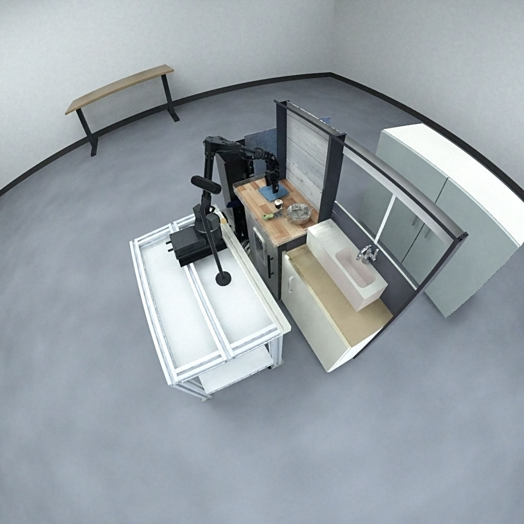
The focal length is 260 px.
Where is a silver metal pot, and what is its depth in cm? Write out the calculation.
Pixel: (297, 216)
Edge pixels: (287, 208), (309, 216)
Span in the image = sqrt((309 - 287)**2 + (216 - 208)**2) = 23 px
Physical span ~ 9.5 cm
Depth = focal length * physical span / span in the image = 260 * 9.5 / 23 = 107.4 cm
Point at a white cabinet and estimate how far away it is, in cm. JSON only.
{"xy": [323, 340], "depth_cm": 98.0}
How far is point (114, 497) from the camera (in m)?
0.759
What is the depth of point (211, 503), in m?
0.790
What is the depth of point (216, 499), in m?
0.804
